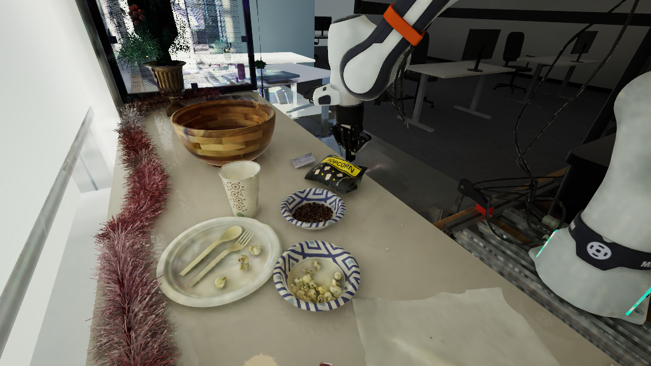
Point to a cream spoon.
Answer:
[226, 236]

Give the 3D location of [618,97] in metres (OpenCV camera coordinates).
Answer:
(0.487, -0.142, 0.452)

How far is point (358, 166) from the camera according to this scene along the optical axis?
2.456 ft

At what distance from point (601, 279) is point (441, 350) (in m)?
0.314

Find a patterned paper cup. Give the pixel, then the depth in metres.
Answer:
(242, 185), 0.573 metres

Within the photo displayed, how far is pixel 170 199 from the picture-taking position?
68.7 cm

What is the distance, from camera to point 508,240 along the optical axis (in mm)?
596

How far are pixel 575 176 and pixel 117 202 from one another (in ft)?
3.628

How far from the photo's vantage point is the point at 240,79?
2.247 metres

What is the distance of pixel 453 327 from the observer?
430 millimetres

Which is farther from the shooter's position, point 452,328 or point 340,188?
point 340,188

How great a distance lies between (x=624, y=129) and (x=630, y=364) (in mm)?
368

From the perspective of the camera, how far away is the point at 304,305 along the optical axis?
0.415 m

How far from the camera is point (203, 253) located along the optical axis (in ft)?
1.722

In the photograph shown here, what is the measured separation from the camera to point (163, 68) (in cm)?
108.8

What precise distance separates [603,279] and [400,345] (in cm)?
37.0

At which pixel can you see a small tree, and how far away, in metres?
[153,25], 1.005 metres

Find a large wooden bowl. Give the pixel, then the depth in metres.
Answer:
(226, 143), 0.729 metres

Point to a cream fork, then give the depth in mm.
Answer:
(210, 266), 501 mm

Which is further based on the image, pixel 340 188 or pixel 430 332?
pixel 340 188

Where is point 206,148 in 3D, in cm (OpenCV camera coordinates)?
(-32.1, -9.4, 73.5)

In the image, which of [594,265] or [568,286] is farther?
[568,286]
